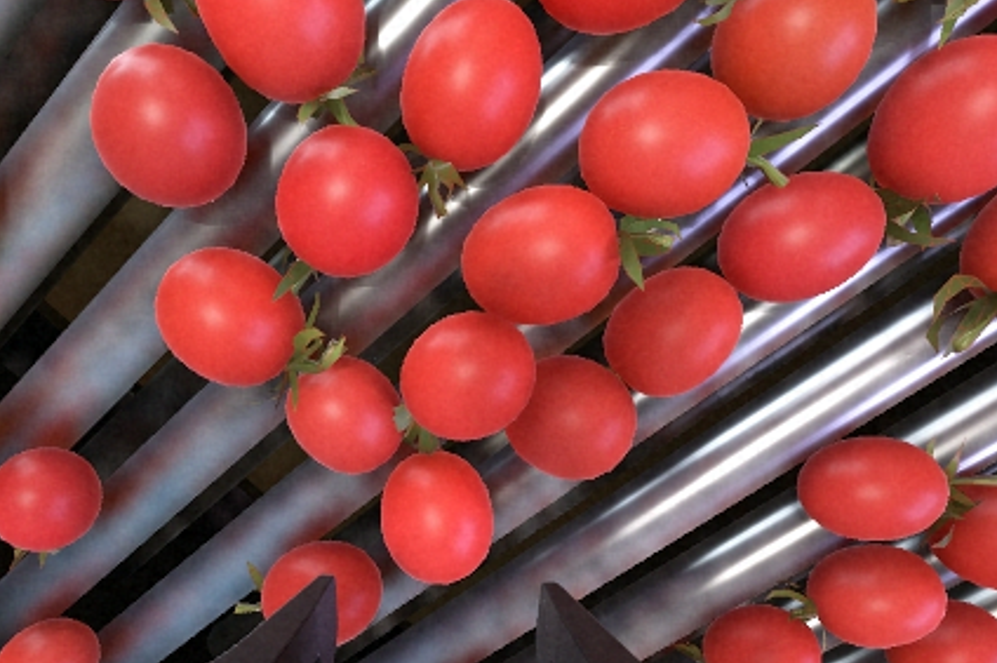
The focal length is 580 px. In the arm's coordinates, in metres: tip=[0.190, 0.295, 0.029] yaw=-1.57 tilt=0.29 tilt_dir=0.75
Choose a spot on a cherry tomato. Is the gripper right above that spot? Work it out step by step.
Cherry tomato: at (436, 532)
Spot straight below the gripper: (454, 562)
Gap right in the image ~ -0.004 m
Gap up in the image ~ 0.008 m
Image right, in the arm's axes = (cos(yaw), sin(yaw)) = (cos(-1.57), sin(-1.57)) = (0.001, -1.000)
Image up, in the arm's axes = (-sin(yaw), cos(yaw)) = (1.000, 0.001)
Move = gap right * image right + gap up * image up = -0.004 * (0.001, -1.000) + 0.008 * (1.000, 0.001) = (0.008, 0.004) m
Goal = tip + move = (0.190, 0.295) + (0.008, 0.004) = (0.198, 0.299) m
Length of the move = sqrt(0.008**2 + 0.004**2) = 0.009 m
Lined up (within 0.02 m)? 0.009 < 0.02, so yes
